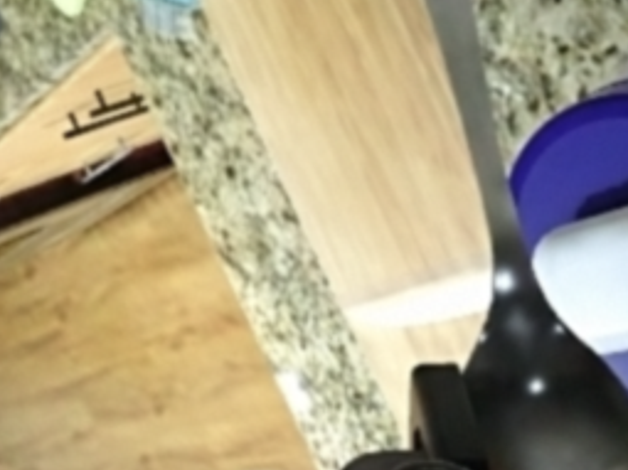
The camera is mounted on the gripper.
Estimate the distance from the camera to pixel [346, 151].
A. 172.8cm
B. 797.5cm
C. 371.2cm
D. 80.4cm

D. 80.4cm

Does pixel [410, 217] sit beyond the 200cm mark from the camera?
A. Yes
B. No

B. No

Depth to pixel [338, 79], please.
A. 47.6cm
B. 28.9cm
C. 78.2cm

C. 78.2cm

Estimate the depth separation of pixel [395, 1] relative to pixel [594, 67].
A. 9.5cm
B. 19.8cm

B. 19.8cm

What is the depth value of pixel [427, 47]?
A. 429.2cm
B. 235.5cm
C. 129.3cm
D. 70.9cm

D. 70.9cm

What is the distance between the camera and pixel [506, 207]?
A. 10.9cm
B. 26.1cm
C. 16.9cm

C. 16.9cm

dist pixel [395, 1] to pixel [594, 67]?
A. 142.4cm
B. 23.0cm
C. 42.2cm
D. 77.5cm

B. 23.0cm

